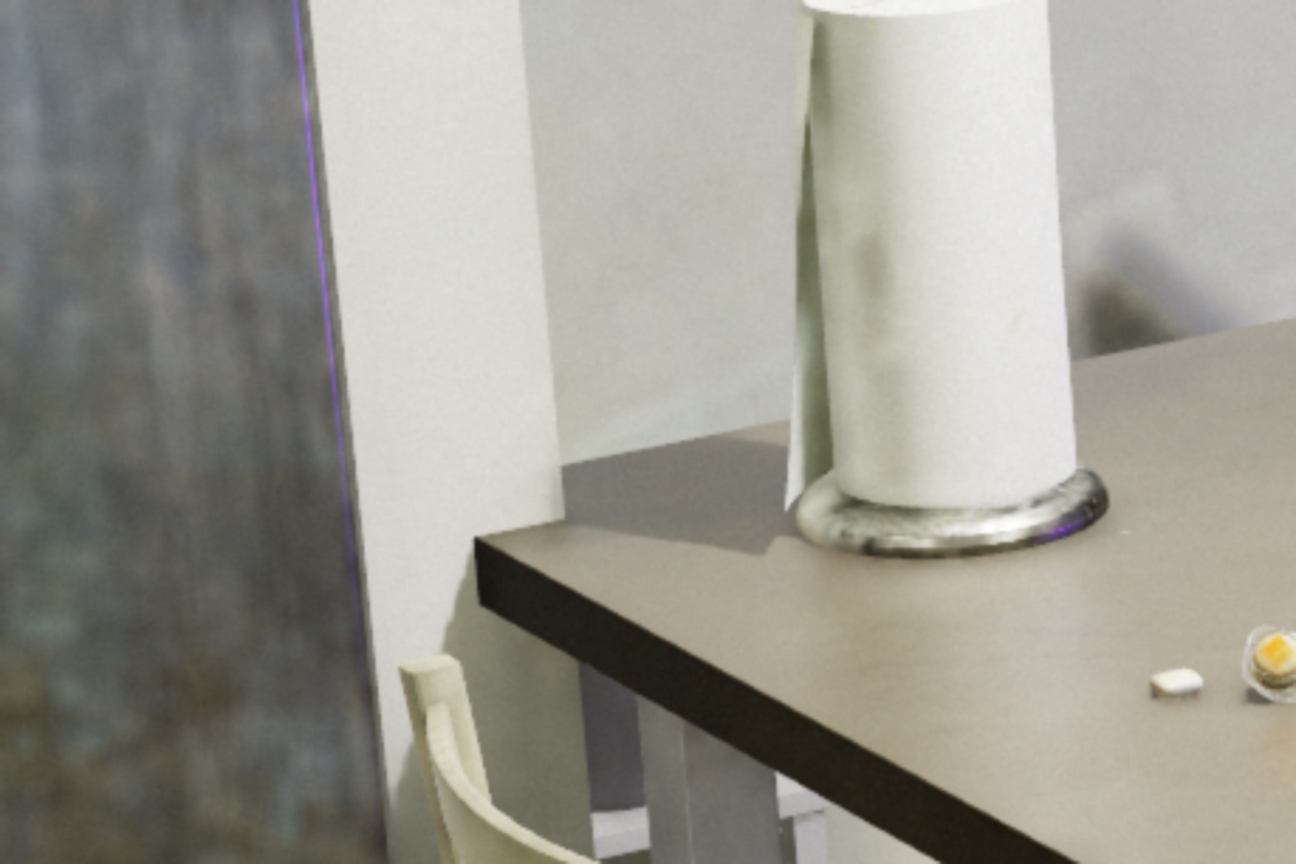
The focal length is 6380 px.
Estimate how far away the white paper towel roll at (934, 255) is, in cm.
357.7
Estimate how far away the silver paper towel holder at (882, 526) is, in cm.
358.7
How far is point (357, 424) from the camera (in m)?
3.568
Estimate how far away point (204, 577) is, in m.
3.478
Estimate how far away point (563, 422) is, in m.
4.398
